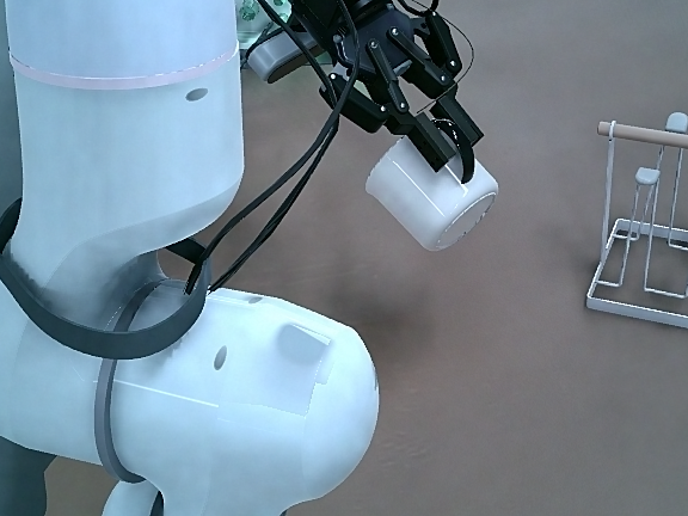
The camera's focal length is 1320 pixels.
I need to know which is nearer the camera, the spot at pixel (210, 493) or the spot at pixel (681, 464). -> The spot at pixel (210, 493), by the look of it.
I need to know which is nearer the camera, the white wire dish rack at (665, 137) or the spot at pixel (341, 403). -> The spot at pixel (341, 403), by the look of it.
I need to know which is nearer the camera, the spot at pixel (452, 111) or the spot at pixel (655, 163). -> The spot at pixel (452, 111), by the look of it.
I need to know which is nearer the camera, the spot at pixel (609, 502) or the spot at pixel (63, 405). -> The spot at pixel (63, 405), by the look of it.
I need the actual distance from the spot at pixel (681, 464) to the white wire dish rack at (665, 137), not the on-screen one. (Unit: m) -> Straight line: 0.30 m.
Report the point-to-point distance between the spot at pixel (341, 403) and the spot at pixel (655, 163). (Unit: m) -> roughly 0.88 m
